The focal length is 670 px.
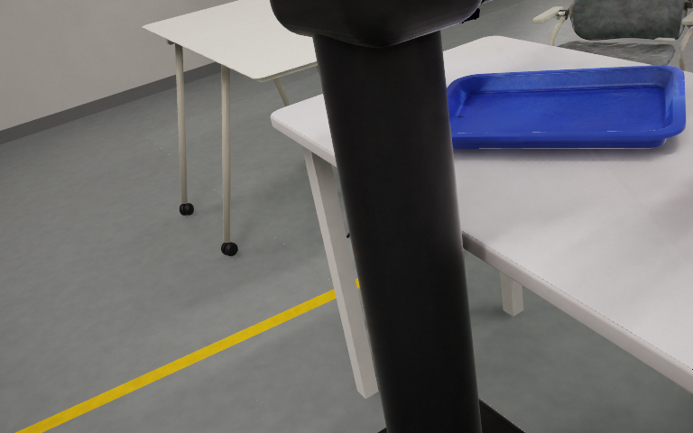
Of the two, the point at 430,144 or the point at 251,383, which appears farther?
the point at 251,383

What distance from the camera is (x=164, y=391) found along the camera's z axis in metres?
1.814

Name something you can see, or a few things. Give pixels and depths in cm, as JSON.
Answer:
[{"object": "blue tray", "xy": [598, 121], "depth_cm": 102.1}]

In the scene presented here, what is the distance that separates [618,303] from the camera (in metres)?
0.646

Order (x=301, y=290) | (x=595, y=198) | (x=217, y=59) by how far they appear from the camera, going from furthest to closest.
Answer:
(x=301, y=290), (x=217, y=59), (x=595, y=198)

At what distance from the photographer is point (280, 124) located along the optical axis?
129.4cm

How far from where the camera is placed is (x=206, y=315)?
2.099 meters

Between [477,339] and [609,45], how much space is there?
1.376 meters

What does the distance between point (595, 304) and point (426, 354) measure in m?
0.213

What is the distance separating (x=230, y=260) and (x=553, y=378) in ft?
4.006

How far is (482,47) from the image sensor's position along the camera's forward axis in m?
1.492

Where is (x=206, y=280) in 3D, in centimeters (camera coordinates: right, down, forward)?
(-48.1, 22.1, 228.2)

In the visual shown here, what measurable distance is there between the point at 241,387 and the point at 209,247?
0.826 meters

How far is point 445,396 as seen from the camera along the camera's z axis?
2.672ft

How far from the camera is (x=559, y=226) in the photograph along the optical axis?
0.785m

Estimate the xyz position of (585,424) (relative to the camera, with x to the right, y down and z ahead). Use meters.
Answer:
(0.525, 0.457, 1.463)

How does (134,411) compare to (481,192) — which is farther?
(134,411)

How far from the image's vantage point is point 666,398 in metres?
1.486
